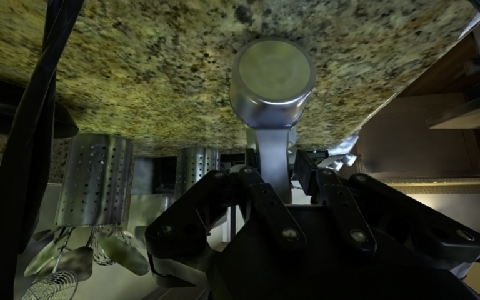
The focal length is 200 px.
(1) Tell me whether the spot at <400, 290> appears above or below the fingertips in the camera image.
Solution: below
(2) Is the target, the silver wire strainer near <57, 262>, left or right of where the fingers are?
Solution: left
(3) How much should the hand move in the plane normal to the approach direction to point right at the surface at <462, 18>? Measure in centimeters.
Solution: right by 13.8 centimeters, up by 10.6 centimeters
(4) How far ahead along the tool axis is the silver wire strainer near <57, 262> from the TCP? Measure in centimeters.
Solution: 9.1 centimeters
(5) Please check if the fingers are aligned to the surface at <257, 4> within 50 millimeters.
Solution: no
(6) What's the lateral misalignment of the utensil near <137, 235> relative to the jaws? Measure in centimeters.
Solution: left by 21.0 centimeters
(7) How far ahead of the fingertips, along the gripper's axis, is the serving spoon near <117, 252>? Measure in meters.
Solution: 0.107 meters
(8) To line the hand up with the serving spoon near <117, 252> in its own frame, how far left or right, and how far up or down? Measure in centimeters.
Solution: left by 24.8 centimeters, down by 23.6 centimeters
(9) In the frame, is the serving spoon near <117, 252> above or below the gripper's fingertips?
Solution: below
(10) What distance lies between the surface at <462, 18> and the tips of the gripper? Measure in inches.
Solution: 6.9 inches
